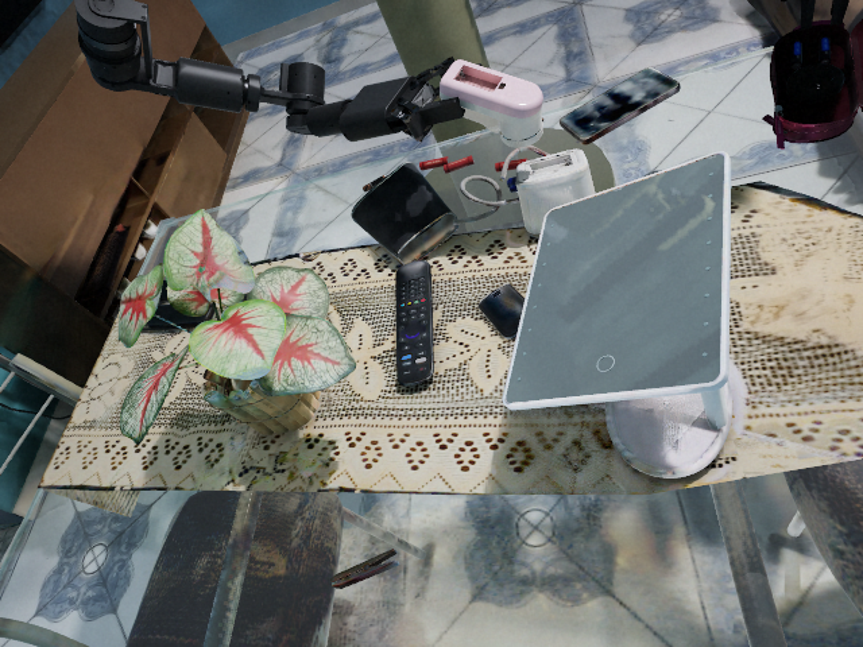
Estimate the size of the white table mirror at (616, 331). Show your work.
Real span ≈ 25.5 cm
Opposite edges: (616, 186), (617, 451)
Apparent span = √((617 − 616)² + (451 − 186)²) = 265 px
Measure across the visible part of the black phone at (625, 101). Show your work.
Real span ≈ 17.2 cm
Opposite edges: (569, 134), (668, 76)
Apparent span = √((668 − 569)² + (134 − 76)²) = 115 px
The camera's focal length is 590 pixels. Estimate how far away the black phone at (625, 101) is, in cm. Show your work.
Depth = focal length × real span / apparent span = 590 × 17.2 / 115 = 88.2 cm
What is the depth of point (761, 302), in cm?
62.4
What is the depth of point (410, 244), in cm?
88.1
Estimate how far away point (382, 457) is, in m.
0.684
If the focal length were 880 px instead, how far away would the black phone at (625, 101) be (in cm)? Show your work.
Depth = focal length × real span / apparent span = 880 × 17.2 / 115 = 131.6 cm
